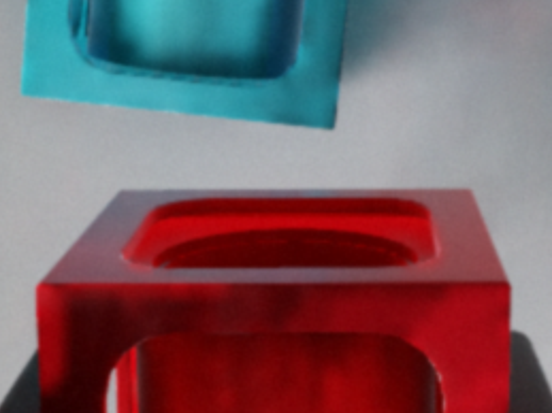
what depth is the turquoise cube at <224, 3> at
roughly 194 mm

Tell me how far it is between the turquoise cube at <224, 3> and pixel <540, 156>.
roughly 71 mm

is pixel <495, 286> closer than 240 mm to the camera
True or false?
true

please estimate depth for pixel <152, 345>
roughly 142 mm

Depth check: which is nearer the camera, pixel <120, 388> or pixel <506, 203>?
pixel <120, 388>

